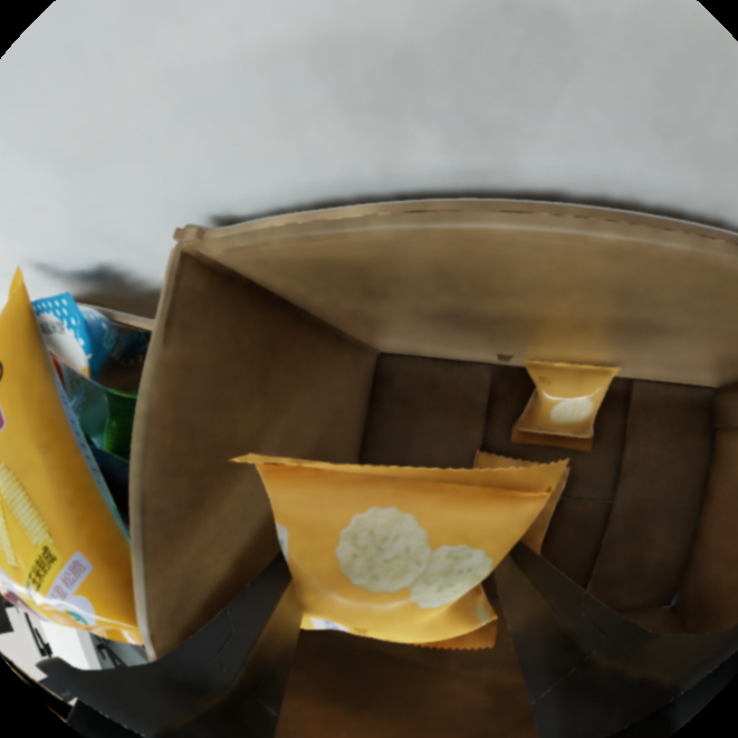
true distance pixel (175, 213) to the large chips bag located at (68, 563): 16 centimetres.
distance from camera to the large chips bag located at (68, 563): 9 centimetres.
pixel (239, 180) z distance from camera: 7 centimetres.
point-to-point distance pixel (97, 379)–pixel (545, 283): 22 centimetres.
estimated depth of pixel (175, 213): 8 centimetres.
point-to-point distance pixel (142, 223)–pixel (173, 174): 4 centimetres.
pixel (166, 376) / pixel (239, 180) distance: 6 centimetres.
